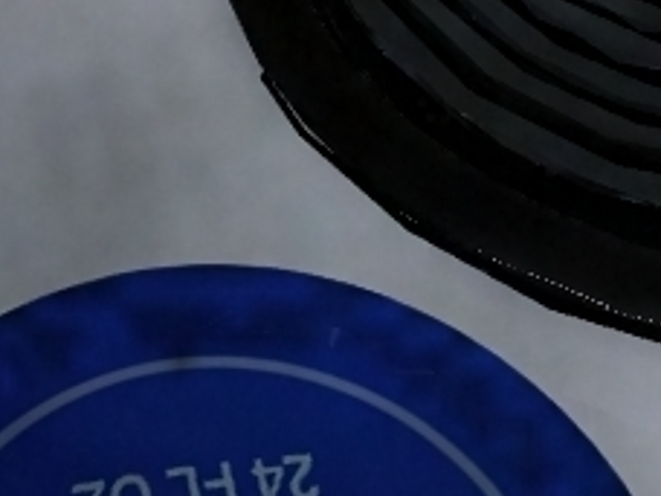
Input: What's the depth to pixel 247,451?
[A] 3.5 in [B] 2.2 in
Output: [A] 3.5 in
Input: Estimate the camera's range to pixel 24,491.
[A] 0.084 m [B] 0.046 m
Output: [A] 0.084 m
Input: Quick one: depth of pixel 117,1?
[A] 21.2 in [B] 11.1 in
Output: [B] 11.1 in
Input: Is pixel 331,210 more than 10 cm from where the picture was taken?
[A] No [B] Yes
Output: [B] Yes
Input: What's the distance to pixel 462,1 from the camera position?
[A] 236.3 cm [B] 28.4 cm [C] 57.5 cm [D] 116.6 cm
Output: [B] 28.4 cm
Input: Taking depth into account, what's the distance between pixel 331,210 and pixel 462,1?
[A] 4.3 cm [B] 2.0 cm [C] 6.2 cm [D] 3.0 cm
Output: [C] 6.2 cm
